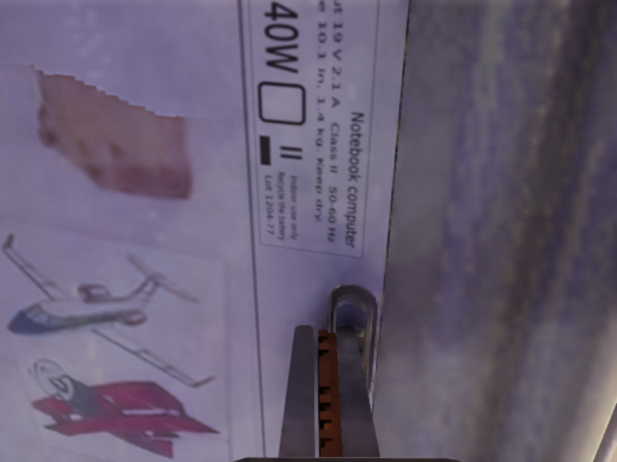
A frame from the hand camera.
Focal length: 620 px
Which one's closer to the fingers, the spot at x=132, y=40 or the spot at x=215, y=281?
The answer is the spot at x=215, y=281.
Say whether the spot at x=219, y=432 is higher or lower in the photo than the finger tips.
In the photo, the spot at x=219, y=432 appears lower than the finger tips.
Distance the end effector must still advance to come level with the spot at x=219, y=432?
1 centimeter.
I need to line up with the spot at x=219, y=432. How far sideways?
My estimate is 3 centimeters left.
